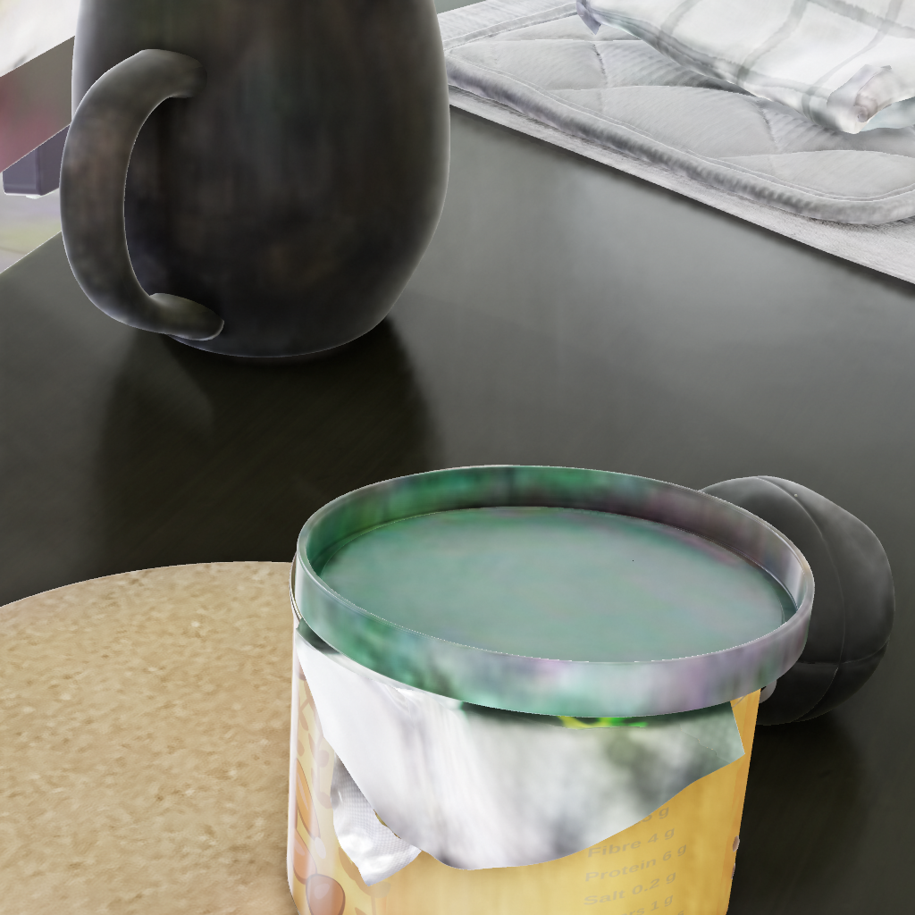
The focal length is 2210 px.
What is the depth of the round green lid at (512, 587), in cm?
38.0
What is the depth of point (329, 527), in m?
0.391
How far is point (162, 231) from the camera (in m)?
0.580
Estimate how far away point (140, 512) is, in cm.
54.4
